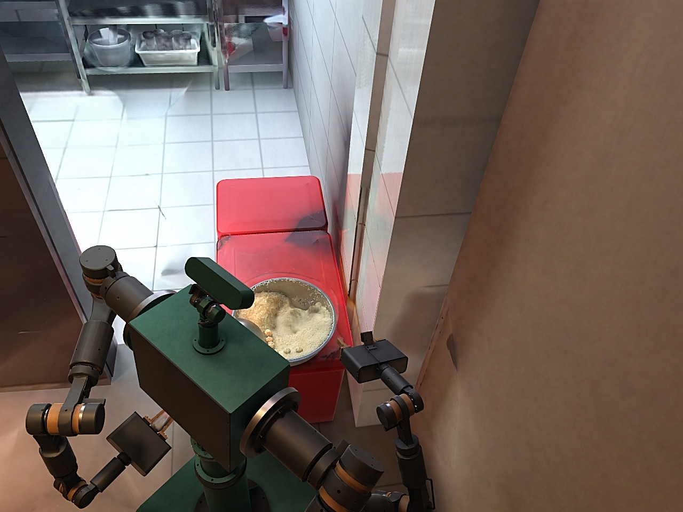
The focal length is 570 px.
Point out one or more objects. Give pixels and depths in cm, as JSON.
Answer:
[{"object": "large steel bowl", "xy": [306, 292], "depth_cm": 208.1}]

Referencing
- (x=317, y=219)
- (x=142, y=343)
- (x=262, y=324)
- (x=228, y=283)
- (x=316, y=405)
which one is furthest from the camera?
(x=317, y=219)

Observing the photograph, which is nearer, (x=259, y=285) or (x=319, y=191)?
(x=259, y=285)

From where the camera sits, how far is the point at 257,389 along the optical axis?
1.137m

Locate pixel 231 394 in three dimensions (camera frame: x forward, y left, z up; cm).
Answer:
(112.1, 21.6, -27.3)

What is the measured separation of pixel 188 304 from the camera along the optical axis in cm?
127.3

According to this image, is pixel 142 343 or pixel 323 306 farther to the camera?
pixel 323 306

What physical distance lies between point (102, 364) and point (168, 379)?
0.217 meters

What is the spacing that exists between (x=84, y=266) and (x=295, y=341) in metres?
0.806

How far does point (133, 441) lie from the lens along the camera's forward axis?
4.906ft

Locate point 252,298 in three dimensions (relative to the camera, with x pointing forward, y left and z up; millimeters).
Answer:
(1096, 172, -83)

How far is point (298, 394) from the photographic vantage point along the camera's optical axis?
1.209 meters

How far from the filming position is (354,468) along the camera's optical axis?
42.24 inches

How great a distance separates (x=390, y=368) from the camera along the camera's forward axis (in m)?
1.359

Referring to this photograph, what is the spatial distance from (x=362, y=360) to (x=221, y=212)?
4.277 feet

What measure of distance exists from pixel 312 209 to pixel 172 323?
1.347 meters

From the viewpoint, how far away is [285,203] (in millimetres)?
2522

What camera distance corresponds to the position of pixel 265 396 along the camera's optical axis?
1.182 meters
